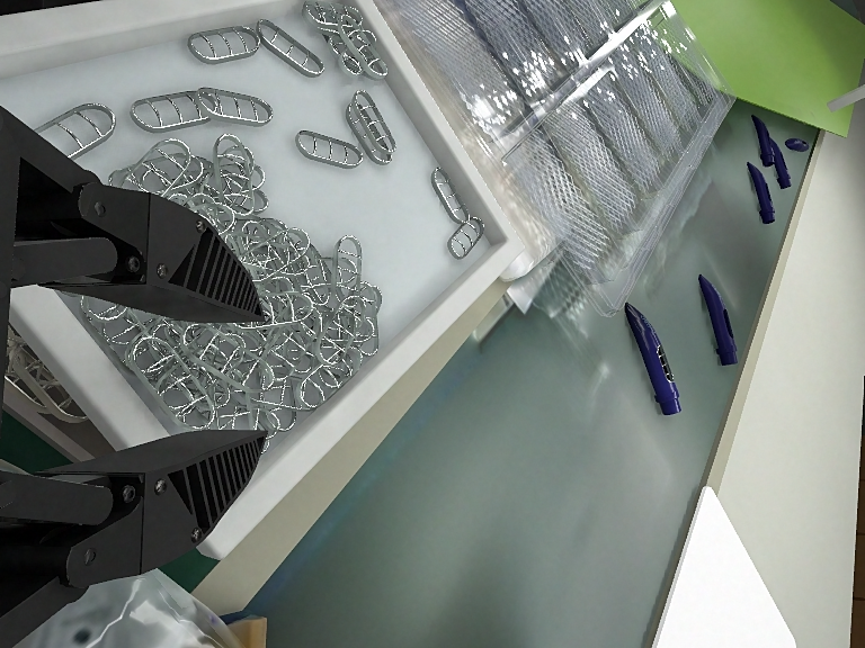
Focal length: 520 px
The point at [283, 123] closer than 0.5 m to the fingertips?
yes
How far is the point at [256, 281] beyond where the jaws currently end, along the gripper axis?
11.3 cm
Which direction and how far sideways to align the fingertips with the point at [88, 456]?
11.3 cm left
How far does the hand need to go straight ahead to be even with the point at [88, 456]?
6.7 cm
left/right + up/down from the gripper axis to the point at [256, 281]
5.0 cm left, 5.4 cm up
